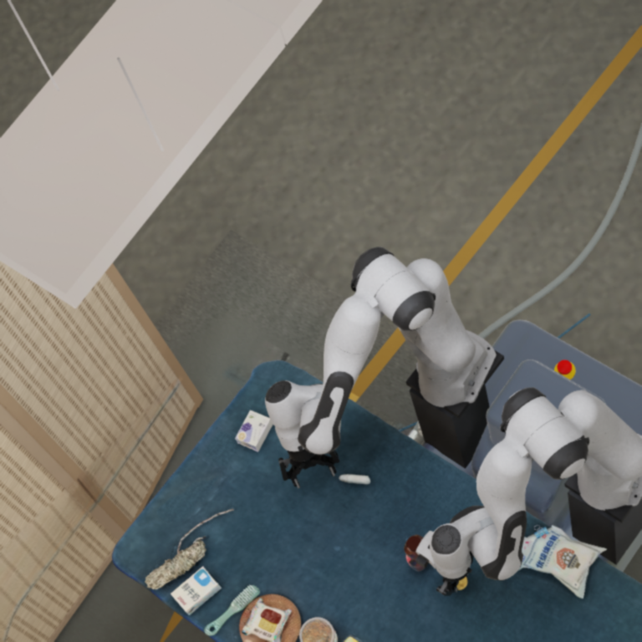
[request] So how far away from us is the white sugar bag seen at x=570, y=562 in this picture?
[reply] ~4.29 meters
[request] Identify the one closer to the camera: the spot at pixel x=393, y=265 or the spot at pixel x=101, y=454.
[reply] the spot at pixel x=393, y=265
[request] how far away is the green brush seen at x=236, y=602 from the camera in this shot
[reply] ~4.43 meters
